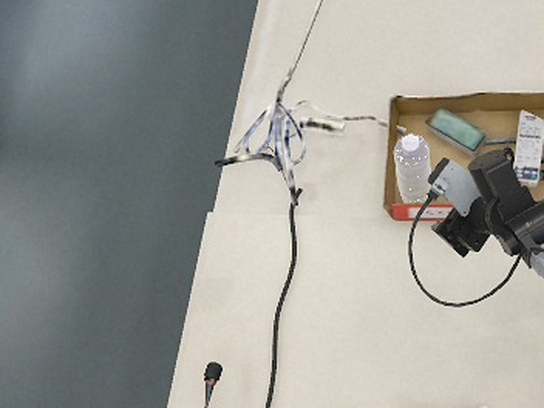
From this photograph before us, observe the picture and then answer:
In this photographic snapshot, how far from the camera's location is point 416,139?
1.671 meters

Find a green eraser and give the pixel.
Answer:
(438, 122)

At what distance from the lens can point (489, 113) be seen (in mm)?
1924

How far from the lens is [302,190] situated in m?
1.929

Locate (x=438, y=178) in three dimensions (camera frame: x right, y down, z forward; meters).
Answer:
(0.242, -0.037, 1.489)

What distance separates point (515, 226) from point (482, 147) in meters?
0.551

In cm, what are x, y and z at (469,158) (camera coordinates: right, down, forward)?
(36.5, -8.5, 189.8)

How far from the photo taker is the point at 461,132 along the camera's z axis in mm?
1883

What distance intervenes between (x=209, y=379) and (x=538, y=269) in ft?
2.073

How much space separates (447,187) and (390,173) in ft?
1.199

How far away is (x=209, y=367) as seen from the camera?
1.743 meters

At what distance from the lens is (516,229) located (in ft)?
4.486

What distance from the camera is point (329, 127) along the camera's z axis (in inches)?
76.60

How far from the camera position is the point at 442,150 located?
191.2 cm

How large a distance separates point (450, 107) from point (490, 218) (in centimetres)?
49.2
